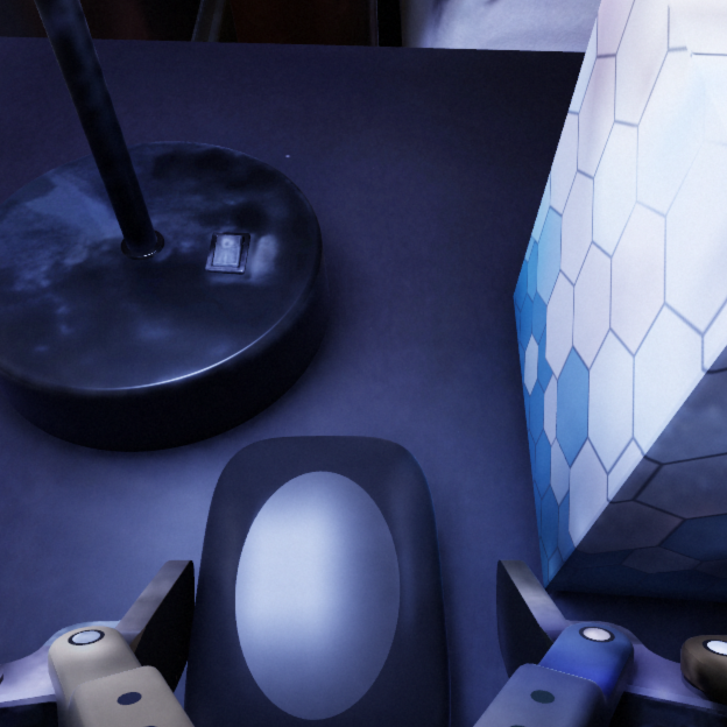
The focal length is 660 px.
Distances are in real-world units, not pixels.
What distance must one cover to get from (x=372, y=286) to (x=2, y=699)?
179mm

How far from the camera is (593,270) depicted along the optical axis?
15.5 centimetres

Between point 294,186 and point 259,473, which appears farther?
point 294,186

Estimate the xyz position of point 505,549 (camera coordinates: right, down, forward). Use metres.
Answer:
(0.041, 0.053, 0.190)

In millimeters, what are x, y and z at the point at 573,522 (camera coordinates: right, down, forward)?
(51, 38, 159)

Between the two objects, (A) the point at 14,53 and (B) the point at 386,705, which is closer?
(B) the point at 386,705

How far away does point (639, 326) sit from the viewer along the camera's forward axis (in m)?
0.126

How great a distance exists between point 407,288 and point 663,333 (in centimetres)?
14.2

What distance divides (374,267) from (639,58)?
0.444 ft

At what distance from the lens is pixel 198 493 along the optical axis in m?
0.199

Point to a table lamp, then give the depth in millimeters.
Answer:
[183,293], 206 millimeters

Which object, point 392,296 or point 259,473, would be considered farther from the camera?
point 392,296

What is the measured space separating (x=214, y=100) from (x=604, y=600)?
10.98 inches

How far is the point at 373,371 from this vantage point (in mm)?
227

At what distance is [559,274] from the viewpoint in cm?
18.5

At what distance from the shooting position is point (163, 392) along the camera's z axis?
186 millimetres

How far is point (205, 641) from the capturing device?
0.479ft

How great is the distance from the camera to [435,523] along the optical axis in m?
0.168
